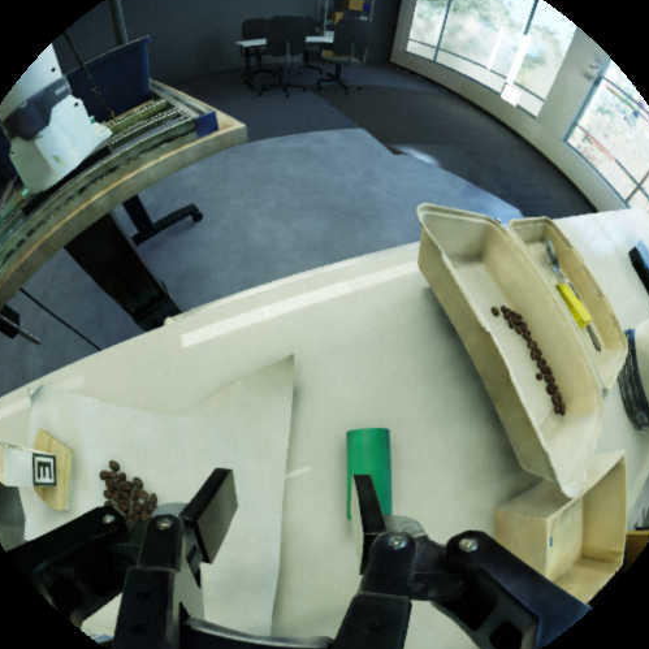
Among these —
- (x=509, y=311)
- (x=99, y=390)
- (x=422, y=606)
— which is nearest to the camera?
(x=422, y=606)

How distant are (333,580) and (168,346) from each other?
0.221m

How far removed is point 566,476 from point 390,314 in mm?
194

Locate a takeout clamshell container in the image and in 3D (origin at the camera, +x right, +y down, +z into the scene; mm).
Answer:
[515, 277], at (199, -49, 229)

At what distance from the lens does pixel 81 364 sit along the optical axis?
0.588 feet

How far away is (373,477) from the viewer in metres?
0.138

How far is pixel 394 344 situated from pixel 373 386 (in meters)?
0.040

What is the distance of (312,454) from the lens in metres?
0.171

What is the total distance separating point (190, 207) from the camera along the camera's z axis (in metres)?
1.299

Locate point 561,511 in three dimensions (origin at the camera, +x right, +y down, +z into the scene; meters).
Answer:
(0.157, 0.124, 0.097)

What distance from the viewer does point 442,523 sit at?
150mm

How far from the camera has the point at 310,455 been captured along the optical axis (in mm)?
170

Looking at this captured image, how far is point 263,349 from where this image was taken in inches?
7.93

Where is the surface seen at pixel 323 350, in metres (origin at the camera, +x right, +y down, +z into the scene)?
(-0.001, 0.020, 0.204)

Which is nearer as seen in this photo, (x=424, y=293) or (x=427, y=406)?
(x=427, y=406)

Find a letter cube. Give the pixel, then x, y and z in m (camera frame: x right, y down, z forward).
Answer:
(51,462), at (-0.234, 0.118, 0.122)

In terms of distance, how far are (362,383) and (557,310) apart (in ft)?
0.696

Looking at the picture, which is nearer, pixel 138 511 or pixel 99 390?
pixel 138 511

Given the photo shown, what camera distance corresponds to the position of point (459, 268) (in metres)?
0.236
